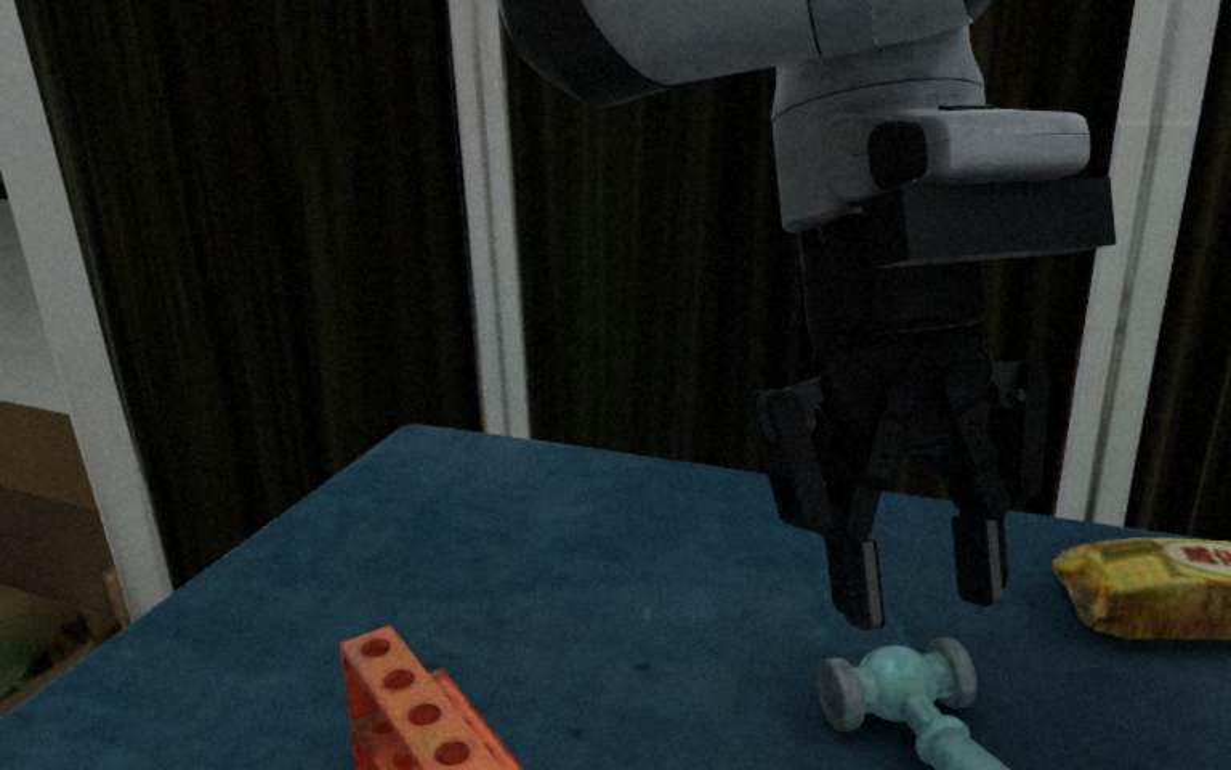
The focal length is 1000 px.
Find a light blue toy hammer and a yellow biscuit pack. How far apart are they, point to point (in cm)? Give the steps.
Light blue toy hammer: at (906, 672), depth ≈ 49.1 cm
Yellow biscuit pack: at (1170, 589), depth ≈ 53.9 cm
Offset across the image ≈ 16.0 cm
Depth offset = 53.9 - 49.1 = 4.8 cm
Straight-line distance = √(offset across the image² + depth offset²) = √(16.0² + 4.8²) = 16.7 cm
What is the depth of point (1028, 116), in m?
0.348
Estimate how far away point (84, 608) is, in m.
1.309
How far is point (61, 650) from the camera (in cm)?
121.4
